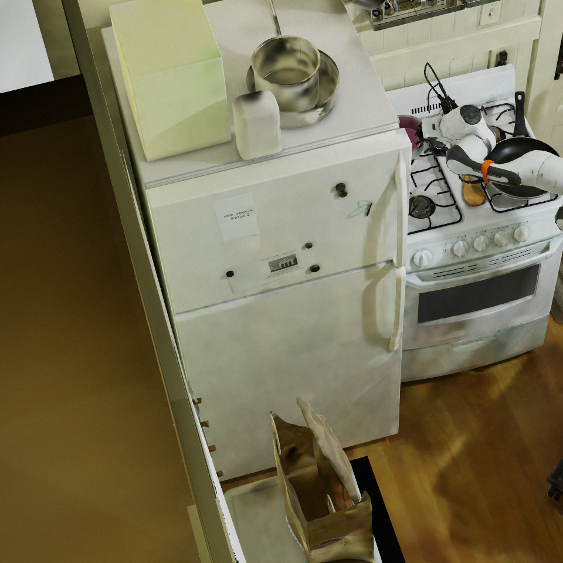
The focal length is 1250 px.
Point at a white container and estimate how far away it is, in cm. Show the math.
Pixel: (248, 108)
Opposite edges: (234, 127), (279, 122)
Apparent span = √((279 − 234)² + (127 − 122)²) = 45 px
Real span ≈ 12.3 cm
Depth = focal length × real span / apparent span = 1250 × 12.3 / 45 = 341.7 cm
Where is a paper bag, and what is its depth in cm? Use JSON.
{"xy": [315, 524], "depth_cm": 358.7}
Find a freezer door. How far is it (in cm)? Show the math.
Pixel: (265, 226)
Opposite edges: (158, 250), (409, 195)
Apparent span = √((409 − 158)² + (250 − 195)²) = 257 px
Real span ≈ 71.7 cm
Depth = focal length × real span / apparent span = 1250 × 71.7 / 257 = 348.7 cm
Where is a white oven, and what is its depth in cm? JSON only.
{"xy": [436, 365], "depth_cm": 472.7}
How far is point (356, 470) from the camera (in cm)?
418.7
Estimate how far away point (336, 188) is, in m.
3.440
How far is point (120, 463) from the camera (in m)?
3.113
